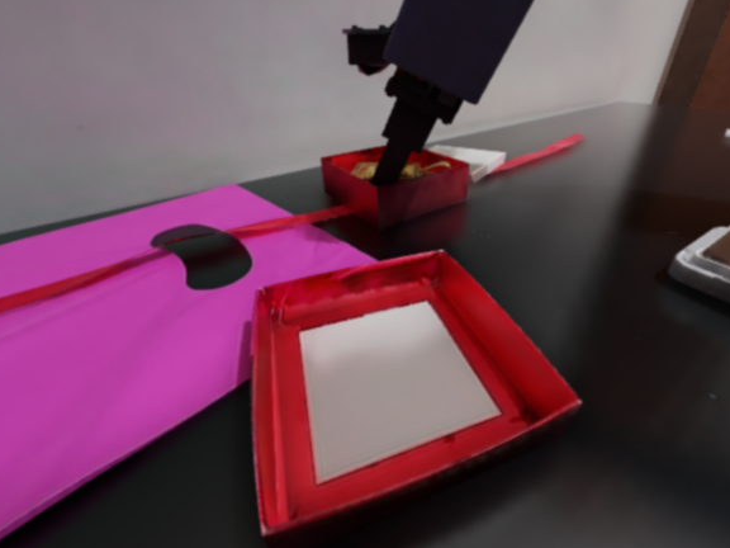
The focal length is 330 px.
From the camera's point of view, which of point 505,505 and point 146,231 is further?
point 146,231

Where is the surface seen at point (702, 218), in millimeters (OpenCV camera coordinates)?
(217, -36, 189)

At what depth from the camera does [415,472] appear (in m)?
0.091

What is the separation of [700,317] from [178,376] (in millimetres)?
199

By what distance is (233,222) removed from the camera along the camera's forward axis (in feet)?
0.712

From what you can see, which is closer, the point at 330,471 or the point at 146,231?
the point at 330,471

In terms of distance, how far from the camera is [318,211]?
0.222 meters

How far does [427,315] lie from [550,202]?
15.3cm

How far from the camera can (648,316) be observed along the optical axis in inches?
5.05

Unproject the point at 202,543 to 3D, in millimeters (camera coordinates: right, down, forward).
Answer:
(-36, 60, 86)

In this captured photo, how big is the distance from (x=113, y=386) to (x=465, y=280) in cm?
12.5

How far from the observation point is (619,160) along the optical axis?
28.8cm

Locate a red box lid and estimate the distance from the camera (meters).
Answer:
(375, 398), 0.109 meters

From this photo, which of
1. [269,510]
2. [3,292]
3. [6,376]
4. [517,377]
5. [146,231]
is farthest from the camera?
[146,231]

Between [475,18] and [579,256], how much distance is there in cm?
12.5

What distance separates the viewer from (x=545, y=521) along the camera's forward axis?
81 millimetres

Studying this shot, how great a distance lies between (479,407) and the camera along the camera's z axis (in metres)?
0.103

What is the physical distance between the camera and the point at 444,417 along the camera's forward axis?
102 mm
